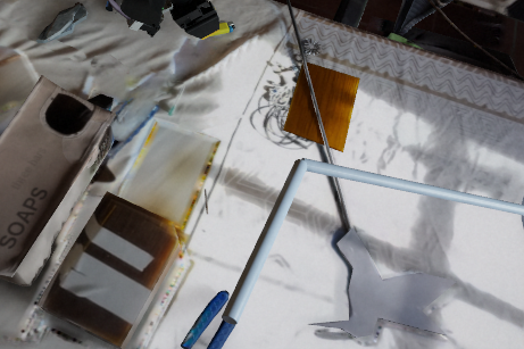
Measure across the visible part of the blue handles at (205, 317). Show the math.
True size ~ 9.5 cm
Edge pixels: (182, 347), (226, 291)
Apparent size = sqrt((226 - 182)**2 + (347 - 291)**2) = 71 px
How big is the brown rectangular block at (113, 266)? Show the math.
True size ~ 17.3 cm
Edge pixels: (79, 328), (146, 209)
Apparent size = sqrt((146 - 79)**2 + (328 - 209)**2) = 137 px
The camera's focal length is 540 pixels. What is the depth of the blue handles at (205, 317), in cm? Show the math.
Depth = focal length * true size / apparent size = 540 * 9.5 / 71 = 72.3 cm
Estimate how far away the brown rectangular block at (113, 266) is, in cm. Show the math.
Depth = focal length * true size / apparent size = 540 * 17.3 / 137 = 68.2 cm
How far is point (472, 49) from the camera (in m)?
1.565
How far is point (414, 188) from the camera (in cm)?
75.1
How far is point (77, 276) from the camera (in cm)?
70.8
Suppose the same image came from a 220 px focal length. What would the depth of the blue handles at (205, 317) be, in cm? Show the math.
Depth = focal length * true size / apparent size = 220 * 9.5 / 71 = 29.4 cm
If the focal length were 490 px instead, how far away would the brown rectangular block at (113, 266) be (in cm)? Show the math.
Depth = focal length * true size / apparent size = 490 * 17.3 / 137 = 61.9 cm
